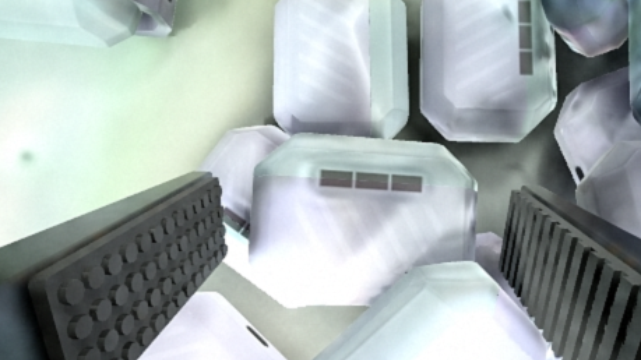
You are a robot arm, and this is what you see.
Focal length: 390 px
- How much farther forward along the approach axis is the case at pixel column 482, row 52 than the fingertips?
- The case at pixel column 482, row 52: 31 mm.
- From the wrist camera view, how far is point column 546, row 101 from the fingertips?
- 67 mm in a straight line.
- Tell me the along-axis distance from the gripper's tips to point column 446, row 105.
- 24 mm more.
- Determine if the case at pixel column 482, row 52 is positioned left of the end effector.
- nope
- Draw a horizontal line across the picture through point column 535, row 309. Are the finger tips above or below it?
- The finger tips appear above point column 535, row 309 in the picture.
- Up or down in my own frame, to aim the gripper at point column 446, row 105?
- Move the gripper up.
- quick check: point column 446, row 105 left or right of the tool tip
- Easy: right.
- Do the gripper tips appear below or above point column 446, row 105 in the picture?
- The gripper tips appear below point column 446, row 105 in the picture.
